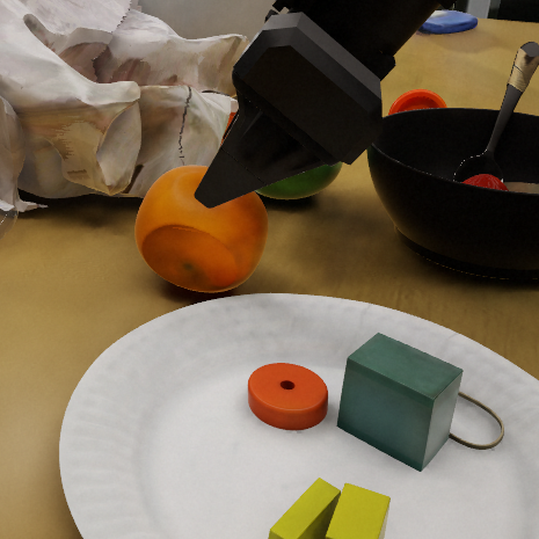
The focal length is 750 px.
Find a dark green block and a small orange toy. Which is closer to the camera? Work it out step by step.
Dark green block: at (417, 391), depth: about 29.9 cm
Small orange toy: at (288, 403), depth: about 33.1 cm
Compare the depths: 29.9 < 33.1
Closer to the camera: dark green block
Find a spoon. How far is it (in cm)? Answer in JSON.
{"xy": [525, 55], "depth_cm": 56.1}
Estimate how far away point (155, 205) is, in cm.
40.8
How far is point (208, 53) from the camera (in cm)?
72.1
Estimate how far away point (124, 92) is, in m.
0.465
